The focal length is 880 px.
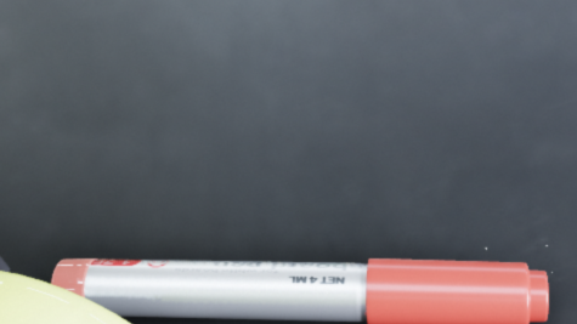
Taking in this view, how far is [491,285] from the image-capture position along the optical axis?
9.18 inches

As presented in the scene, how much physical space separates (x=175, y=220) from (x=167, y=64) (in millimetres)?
105

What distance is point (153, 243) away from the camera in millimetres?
288

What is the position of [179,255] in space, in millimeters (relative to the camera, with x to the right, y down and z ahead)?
(-35, 30, 282)

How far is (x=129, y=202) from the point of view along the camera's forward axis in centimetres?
30.7

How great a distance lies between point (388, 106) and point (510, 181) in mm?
63

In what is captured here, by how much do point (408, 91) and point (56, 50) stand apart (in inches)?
6.37

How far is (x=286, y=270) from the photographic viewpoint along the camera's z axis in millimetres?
247

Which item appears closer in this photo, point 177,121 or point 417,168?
point 417,168

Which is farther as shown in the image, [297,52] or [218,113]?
[297,52]

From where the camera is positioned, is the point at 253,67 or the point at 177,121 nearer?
the point at 177,121

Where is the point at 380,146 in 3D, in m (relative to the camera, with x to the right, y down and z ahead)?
(0.033, -0.006, 0.319)

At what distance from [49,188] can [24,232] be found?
0.023 meters

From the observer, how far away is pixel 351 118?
1.101 feet

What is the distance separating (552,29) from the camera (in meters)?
0.376

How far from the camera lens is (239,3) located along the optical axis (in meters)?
0.422

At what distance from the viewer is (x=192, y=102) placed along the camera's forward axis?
35.5 centimetres

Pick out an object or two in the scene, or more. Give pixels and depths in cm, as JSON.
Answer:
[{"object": "marker", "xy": [235, 289], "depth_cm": 24.6}]
